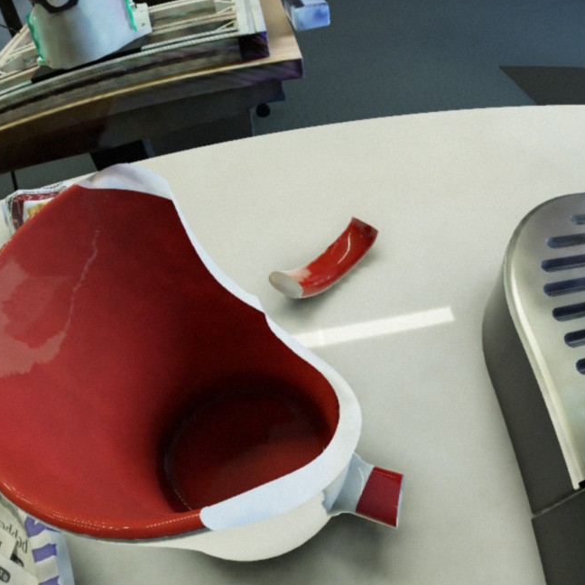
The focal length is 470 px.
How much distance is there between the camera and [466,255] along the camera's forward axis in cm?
22.0

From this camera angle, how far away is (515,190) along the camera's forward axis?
24.7cm

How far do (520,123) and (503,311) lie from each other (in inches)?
7.65

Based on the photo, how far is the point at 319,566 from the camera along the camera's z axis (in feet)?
0.471

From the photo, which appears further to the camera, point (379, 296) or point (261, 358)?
point (379, 296)

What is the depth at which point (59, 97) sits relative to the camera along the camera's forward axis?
56.8 centimetres

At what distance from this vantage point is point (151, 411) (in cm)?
15.7

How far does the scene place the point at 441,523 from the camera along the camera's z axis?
148 mm

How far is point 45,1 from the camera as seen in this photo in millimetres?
474

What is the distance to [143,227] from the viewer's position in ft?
0.388

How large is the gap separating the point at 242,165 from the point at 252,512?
0.240 metres

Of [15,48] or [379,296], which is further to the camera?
[15,48]

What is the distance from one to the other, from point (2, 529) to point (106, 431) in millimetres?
84

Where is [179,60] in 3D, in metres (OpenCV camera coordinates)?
(-0.149, -0.315, 0.570)

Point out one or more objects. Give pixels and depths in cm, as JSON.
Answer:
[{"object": "broken white mug", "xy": [189, 450], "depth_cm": 16.7}, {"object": "small shard", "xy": [346, 253], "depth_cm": 21.8}, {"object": "drip tray", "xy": [506, 365], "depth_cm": 16.2}, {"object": "small rounded block", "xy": [302, 13], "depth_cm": 58.6}]

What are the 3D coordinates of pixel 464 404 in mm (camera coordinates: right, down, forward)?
(69, 44, 175)

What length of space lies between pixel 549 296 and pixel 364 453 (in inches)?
3.51

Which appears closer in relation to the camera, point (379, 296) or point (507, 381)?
point (507, 381)
